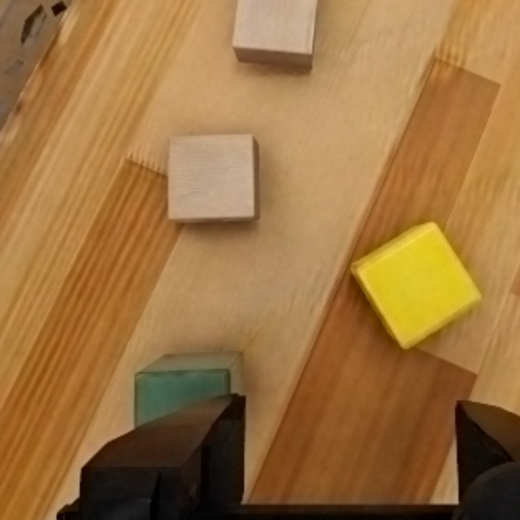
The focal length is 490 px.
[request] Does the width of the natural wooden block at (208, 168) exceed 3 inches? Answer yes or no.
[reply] No.
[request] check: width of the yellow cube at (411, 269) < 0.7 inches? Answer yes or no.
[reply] No.
